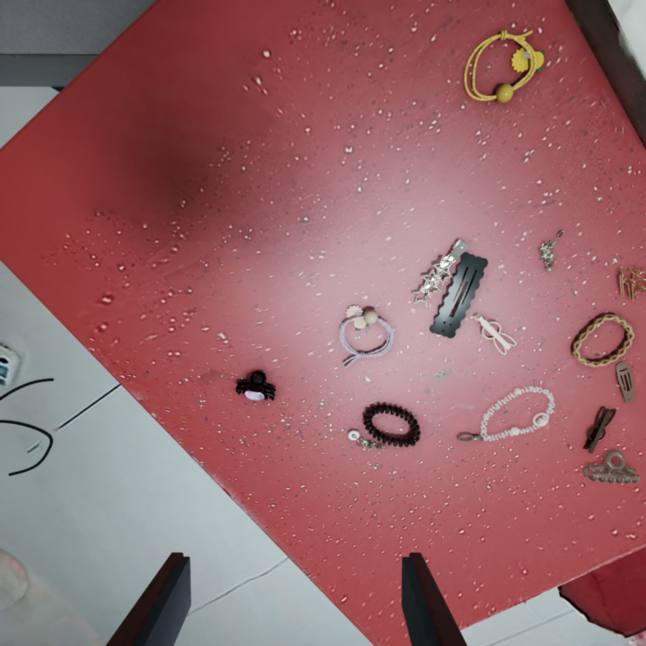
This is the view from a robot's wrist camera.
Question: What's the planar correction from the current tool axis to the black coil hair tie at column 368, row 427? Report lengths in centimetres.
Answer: To center the black coil hair tie at column 368, row 427 on the tool axis, the gripper moves 5.9 centimetres to the right and 3.5 centimetres down.

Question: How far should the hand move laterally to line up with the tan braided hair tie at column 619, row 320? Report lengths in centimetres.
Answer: 30.4 centimetres to the right to line up with the tan braided hair tie at column 619, row 320.

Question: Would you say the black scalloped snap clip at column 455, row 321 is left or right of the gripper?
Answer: It's right for the black scalloped snap clip at column 455, row 321.

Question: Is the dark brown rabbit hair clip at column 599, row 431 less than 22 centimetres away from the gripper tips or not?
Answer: no

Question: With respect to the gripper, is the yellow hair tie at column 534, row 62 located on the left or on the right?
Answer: My answer: right.

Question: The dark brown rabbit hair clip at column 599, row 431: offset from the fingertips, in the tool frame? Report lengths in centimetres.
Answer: Measured from the fingertips in the gripper frame, the dark brown rabbit hair clip at column 599, row 431 lies 31.4 centimetres to the right, 4.1 centimetres down and 26.8 centimetres forward.

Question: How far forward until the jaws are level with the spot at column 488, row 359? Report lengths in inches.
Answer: Around 9.9 inches forward.

